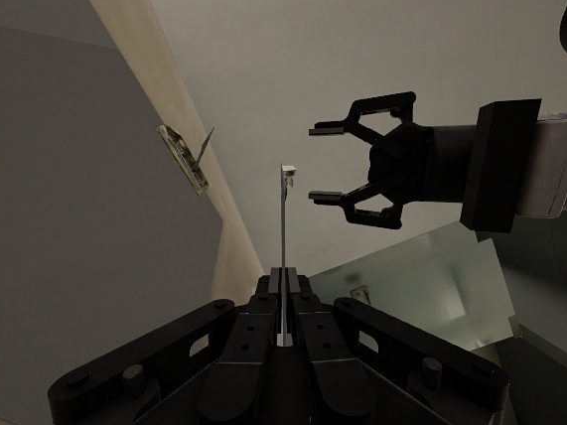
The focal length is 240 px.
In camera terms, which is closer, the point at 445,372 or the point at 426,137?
the point at 445,372

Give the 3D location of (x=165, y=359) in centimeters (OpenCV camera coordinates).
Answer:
(-3.8, 4.8, 7.9)

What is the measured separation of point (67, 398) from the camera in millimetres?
61

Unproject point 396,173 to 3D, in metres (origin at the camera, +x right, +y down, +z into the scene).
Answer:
(0.115, -0.040, 0.244)

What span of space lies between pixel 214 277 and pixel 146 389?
243 millimetres

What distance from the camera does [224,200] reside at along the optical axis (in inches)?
18.91

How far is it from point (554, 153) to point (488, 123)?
0.135 ft

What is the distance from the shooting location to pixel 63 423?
6.1cm

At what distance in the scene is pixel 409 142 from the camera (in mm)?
239

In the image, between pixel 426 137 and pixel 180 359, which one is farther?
pixel 426 137

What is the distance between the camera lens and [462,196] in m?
0.221

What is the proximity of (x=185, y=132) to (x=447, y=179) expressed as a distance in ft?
1.235

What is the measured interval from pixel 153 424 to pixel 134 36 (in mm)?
461

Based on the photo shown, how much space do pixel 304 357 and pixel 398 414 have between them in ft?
0.092

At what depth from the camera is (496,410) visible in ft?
0.204

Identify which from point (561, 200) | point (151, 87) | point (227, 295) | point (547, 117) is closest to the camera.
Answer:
point (561, 200)

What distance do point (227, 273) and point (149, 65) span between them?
0.326m

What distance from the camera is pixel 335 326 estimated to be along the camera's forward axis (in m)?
0.080

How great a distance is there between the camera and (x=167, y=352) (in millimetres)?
80

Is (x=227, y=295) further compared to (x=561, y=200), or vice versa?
(x=227, y=295)

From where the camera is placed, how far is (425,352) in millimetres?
74

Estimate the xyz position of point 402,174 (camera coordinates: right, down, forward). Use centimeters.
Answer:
(12.2, -3.9, 24.7)

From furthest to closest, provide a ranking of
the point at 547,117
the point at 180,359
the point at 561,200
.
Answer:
the point at 547,117
the point at 561,200
the point at 180,359
